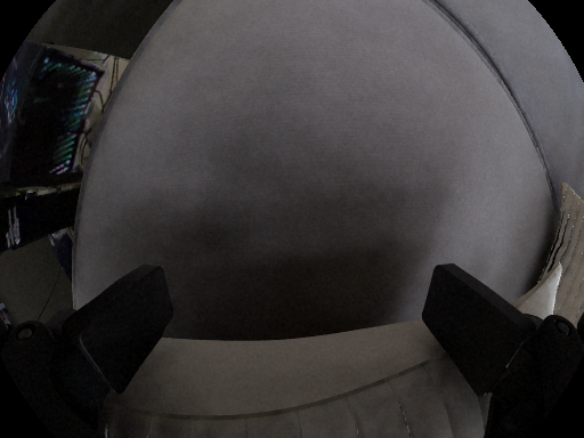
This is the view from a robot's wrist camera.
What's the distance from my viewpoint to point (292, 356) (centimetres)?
Point (292, 356) sits about 6.5 centimetres away.

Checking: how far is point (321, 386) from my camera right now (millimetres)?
It's roughly 46 millimetres from the lens.

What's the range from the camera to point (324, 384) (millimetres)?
Close to 46 millimetres.

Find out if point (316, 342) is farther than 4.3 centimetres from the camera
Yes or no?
yes

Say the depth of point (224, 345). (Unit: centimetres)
The camera is 7.9 centimetres from point (224, 345).

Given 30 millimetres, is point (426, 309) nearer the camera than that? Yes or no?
no

